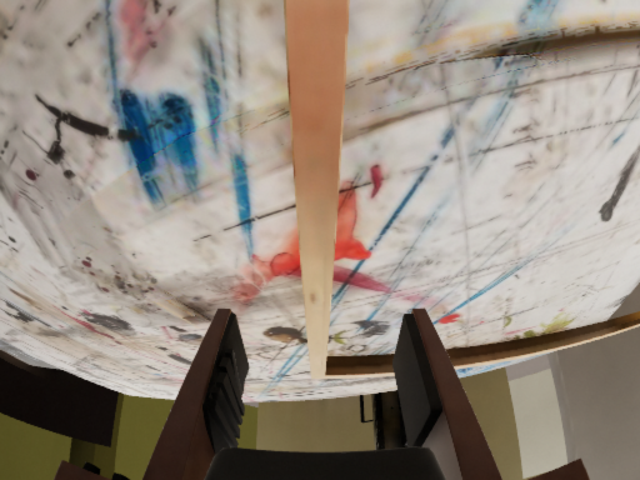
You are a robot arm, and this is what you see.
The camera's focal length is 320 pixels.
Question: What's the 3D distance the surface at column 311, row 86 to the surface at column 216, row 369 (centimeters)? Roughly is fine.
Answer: approximately 7 cm

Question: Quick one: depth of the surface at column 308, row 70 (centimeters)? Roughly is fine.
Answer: approximately 6 cm

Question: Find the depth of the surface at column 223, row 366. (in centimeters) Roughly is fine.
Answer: approximately 7 cm

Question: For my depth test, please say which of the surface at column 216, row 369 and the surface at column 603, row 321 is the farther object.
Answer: the surface at column 603, row 321

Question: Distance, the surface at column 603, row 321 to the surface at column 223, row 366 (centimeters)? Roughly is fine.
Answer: approximately 40 cm

